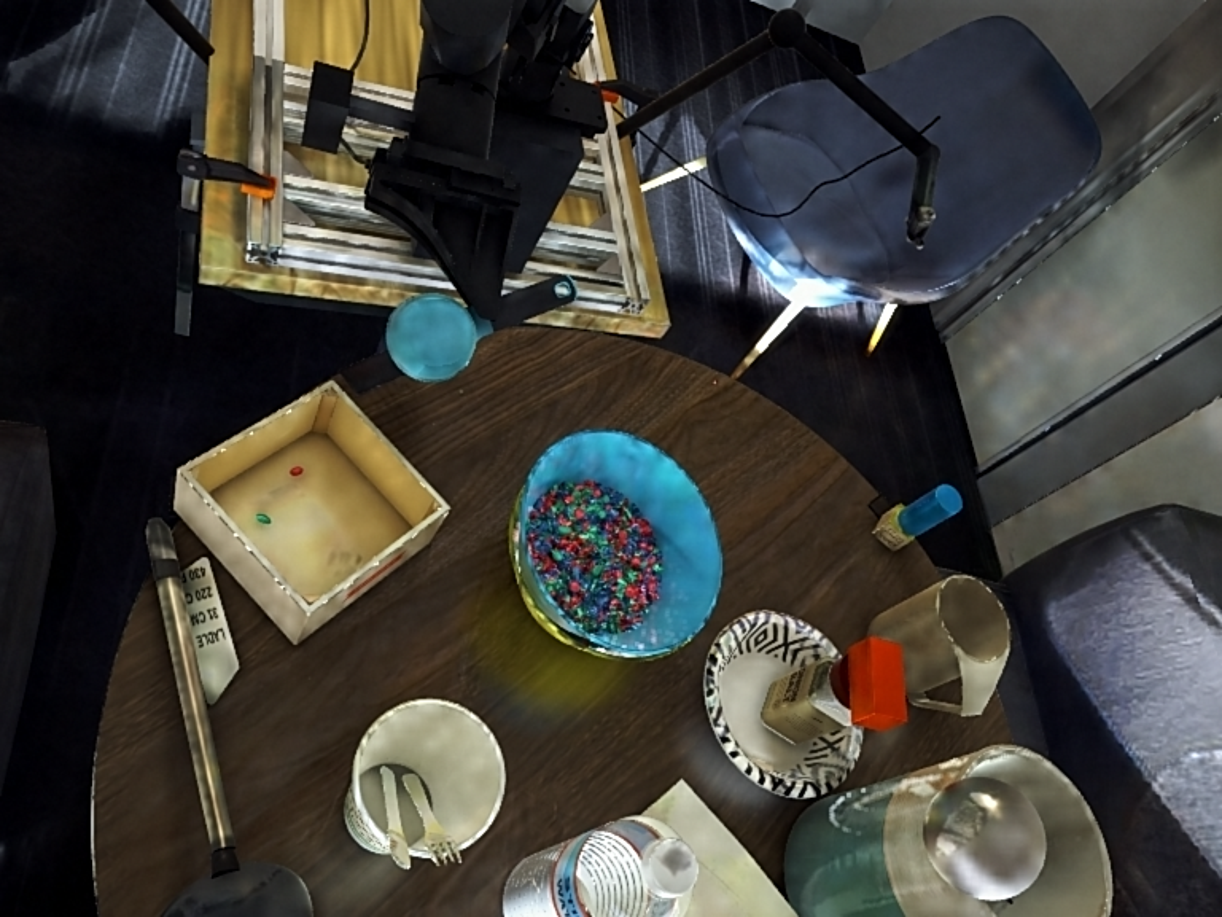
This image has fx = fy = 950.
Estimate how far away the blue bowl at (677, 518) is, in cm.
74.4
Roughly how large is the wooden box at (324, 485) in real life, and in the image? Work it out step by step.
Actual span ~ 14.3 cm
Opposite edges: (229, 571), (383, 434)
Span in pixels = sqrt((383 - 229)**2 + (571 - 434)**2) = 206 px
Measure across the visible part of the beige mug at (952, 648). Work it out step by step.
Actual span ~ 10.5 cm
Opposite edges: (917, 594), (987, 702)
Span in pixels = sqrt((987 - 917)**2 + (702 - 594)**2) = 129 px
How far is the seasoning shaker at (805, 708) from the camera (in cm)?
73.6
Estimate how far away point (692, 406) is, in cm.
93.4
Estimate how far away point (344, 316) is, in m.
2.05
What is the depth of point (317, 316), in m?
2.02
